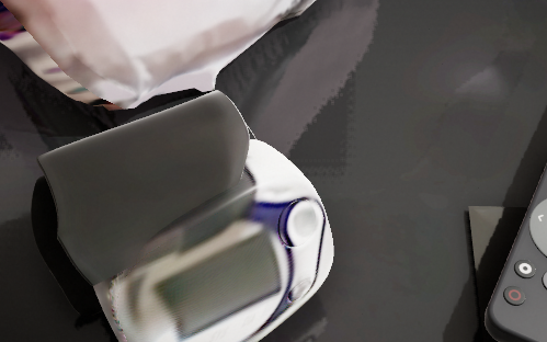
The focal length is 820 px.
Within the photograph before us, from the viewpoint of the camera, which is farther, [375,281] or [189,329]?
[375,281]

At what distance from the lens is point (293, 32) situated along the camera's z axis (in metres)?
0.38

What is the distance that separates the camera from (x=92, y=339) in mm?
293

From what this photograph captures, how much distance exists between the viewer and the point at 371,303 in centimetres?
30.0

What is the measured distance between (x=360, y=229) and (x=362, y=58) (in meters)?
0.09

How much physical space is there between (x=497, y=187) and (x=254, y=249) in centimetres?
12.4

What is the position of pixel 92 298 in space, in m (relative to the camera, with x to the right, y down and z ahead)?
(-0.065, 0.046, 0.294)

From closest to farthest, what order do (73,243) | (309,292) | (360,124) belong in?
(73,243), (309,292), (360,124)

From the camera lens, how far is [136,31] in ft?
1.03

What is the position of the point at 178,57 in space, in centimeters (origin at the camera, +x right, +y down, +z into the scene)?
(-3.8, -4.5, 32.8)

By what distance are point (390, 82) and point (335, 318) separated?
0.12 m

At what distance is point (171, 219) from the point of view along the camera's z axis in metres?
0.24

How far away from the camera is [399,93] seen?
0.36 m

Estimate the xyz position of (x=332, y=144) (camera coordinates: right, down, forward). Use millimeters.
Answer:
(25, -11, 344)

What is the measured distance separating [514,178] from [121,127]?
16.0cm

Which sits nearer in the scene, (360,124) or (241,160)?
(241,160)

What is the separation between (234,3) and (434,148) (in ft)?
0.33

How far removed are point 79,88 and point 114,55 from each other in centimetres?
2.8

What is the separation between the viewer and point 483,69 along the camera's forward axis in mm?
368

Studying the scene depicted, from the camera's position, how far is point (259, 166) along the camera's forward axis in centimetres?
25.6

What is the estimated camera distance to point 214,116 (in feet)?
0.89

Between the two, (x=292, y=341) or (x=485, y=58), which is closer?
(x=292, y=341)

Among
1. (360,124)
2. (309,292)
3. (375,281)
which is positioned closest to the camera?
(309,292)
